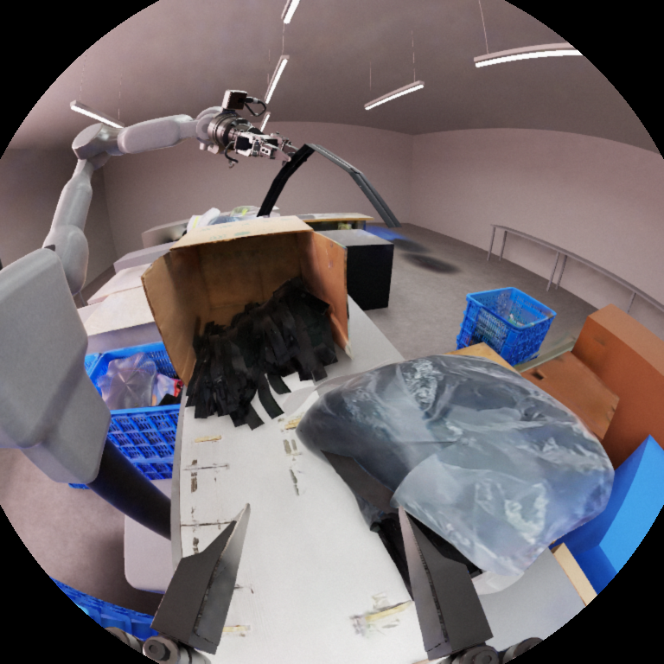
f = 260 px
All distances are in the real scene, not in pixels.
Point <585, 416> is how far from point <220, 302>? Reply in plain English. Best guess: 1.284 m.
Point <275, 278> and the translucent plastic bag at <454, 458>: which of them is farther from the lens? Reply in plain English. Point <275, 278> is farther.
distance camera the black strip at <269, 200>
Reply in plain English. The camera is 0.397 m from the black strip at <269, 200>.
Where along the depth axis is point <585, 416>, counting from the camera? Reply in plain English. About 0.438 m.
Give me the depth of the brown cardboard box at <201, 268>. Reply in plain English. It's 0.836 m away.
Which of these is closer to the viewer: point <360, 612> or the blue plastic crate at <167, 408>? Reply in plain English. It looks like point <360, 612> is nearer.
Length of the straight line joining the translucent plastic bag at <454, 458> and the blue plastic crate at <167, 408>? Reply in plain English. About 0.788 m, straight-line.
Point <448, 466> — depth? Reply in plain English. Depth: 0.264 m.
